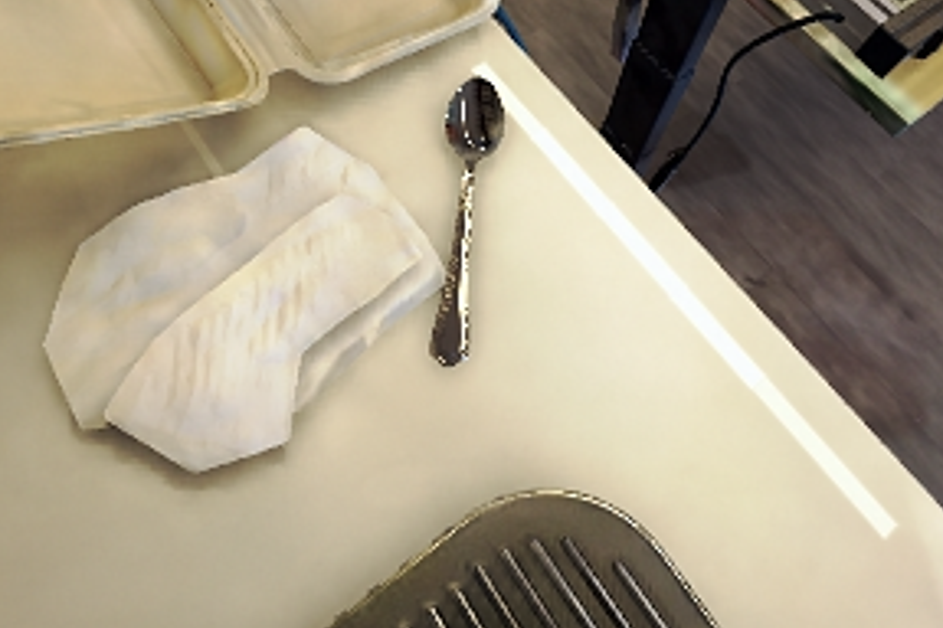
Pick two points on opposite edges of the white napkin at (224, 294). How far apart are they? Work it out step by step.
Real size ≈ 13.5 cm
Opposite edges: (150, 199), (310, 403)
Size in the image = √((310 − 150)² + (403 − 199)²) = 259 px
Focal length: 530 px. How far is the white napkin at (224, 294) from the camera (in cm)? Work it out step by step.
Distance from the camera = focal length × real size / size in the image = 530 × 13.5 / 259 = 27.6 cm
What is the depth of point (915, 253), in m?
1.396
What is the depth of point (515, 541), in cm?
20.6
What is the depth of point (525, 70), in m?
0.350
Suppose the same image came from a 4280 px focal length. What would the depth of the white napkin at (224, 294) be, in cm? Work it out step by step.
Distance from the camera = focal length × real size / size in the image = 4280 × 13.5 / 259 = 223.1 cm
